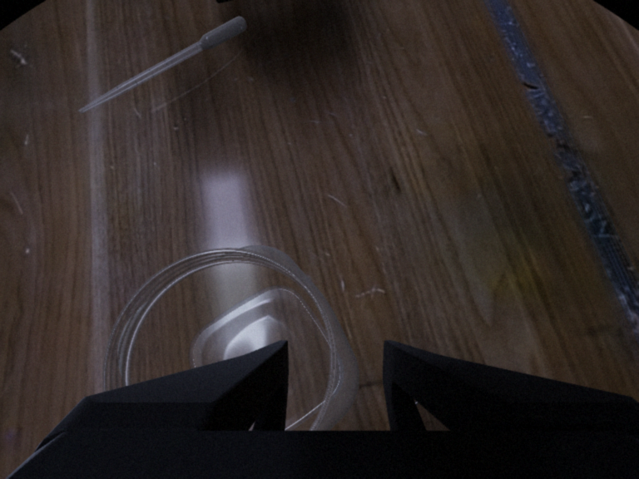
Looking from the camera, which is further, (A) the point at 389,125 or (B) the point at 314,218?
(A) the point at 389,125

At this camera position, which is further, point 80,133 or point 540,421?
point 80,133

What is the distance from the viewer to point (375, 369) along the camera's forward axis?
0.25 metres

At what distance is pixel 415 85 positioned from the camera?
1.052 feet

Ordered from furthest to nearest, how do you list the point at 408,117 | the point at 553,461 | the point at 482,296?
the point at 408,117
the point at 482,296
the point at 553,461

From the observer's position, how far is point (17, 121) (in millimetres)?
308

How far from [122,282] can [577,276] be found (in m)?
0.32

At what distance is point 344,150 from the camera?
0.989 feet

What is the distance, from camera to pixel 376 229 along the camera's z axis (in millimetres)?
282

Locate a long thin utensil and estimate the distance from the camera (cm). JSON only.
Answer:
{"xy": [225, 33], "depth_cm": 32.4}

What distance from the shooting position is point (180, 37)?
1.098 ft

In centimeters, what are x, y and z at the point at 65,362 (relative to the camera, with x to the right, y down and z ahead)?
(-16.5, 8.0, 25.3)

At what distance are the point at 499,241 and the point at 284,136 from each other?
7.03 inches

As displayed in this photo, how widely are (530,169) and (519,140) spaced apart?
0.03m

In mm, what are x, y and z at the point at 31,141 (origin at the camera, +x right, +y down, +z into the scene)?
(-224, -76, 303)

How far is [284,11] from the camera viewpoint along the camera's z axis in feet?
1.13

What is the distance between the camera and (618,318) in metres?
0.26

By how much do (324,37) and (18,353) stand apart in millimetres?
330
